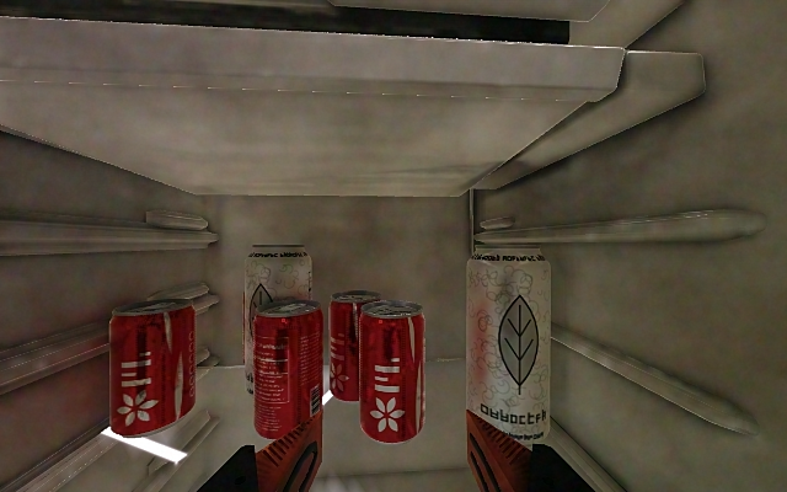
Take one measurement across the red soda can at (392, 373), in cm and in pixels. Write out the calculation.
Physical size ≈ 5.2 cm
Endpoints: (359, 373), (424, 373)
Size in pixels = 424 - 359 = 65 px
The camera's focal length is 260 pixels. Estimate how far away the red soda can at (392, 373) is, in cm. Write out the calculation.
Distance from the camera = focal length * physical size / size in pixels = 260 * 5.2 / 65 = 20.8 cm
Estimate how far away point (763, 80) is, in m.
0.108
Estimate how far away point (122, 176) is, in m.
0.242
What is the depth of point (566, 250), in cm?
21.9
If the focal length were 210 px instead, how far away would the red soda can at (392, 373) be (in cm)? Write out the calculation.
Distance from the camera = focal length * physical size / size in pixels = 210 * 5.2 / 65 = 16.8 cm
